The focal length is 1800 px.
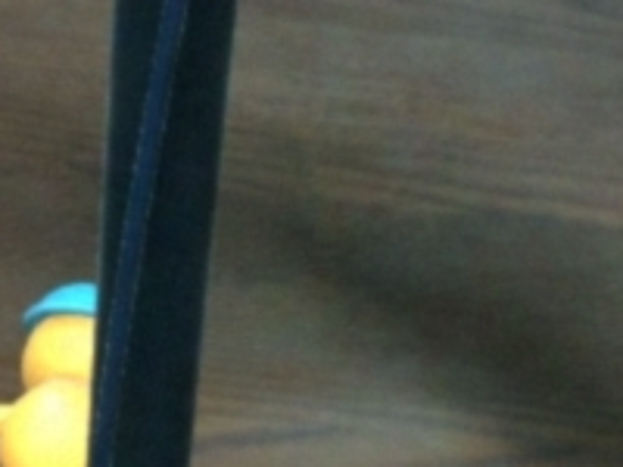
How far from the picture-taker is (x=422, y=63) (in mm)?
1042

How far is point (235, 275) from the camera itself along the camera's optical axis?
2.783ft

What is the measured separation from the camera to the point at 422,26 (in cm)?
108.0

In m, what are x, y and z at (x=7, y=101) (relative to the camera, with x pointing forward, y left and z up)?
(0.951, 0.154, 0.067)

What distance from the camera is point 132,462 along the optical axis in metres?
0.427

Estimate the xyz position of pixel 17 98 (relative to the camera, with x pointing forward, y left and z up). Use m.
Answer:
(0.955, 0.150, 0.069)

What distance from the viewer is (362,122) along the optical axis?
0.978 m

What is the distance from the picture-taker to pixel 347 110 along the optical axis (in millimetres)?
987

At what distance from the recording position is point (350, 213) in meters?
0.904

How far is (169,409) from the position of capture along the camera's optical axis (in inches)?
16.54

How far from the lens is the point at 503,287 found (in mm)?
866

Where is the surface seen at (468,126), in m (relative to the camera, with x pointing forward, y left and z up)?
(0.990, -0.086, 0.059)

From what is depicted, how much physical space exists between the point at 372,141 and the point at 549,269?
13.4cm
